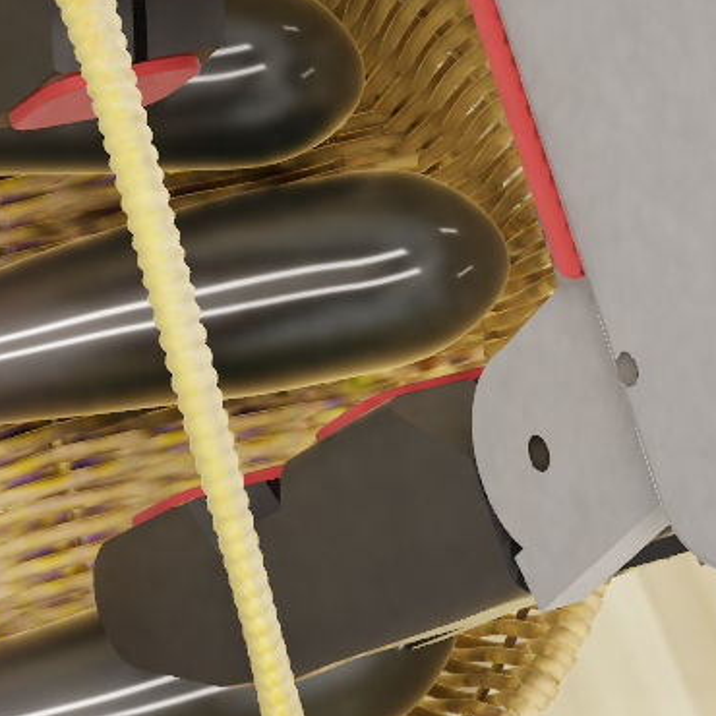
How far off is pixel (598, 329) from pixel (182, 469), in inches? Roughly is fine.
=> 10 in
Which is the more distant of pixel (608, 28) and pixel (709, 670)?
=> pixel (709, 670)
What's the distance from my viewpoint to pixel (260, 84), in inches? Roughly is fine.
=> 29 in
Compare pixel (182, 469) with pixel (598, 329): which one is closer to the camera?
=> pixel (598, 329)
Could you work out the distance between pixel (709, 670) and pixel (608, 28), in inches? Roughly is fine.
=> 12 in
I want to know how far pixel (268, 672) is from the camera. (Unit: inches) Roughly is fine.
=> 20 in
